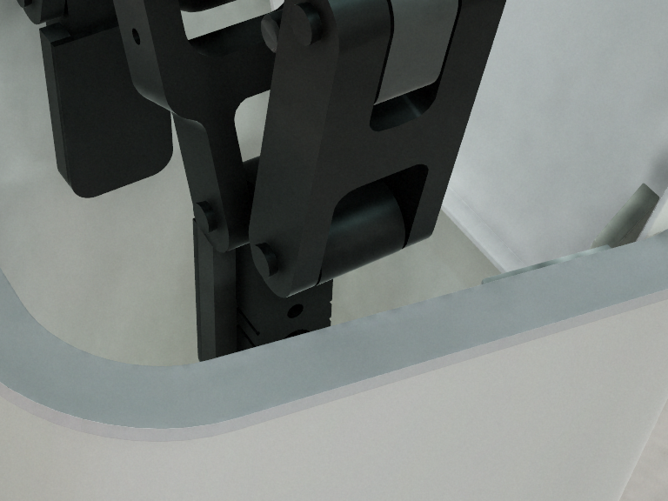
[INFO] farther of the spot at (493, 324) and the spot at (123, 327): the spot at (123, 327)
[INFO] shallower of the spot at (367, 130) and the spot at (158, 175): the spot at (367, 130)
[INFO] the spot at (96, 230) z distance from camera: 14.4 inches
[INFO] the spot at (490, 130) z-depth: 11.4 inches
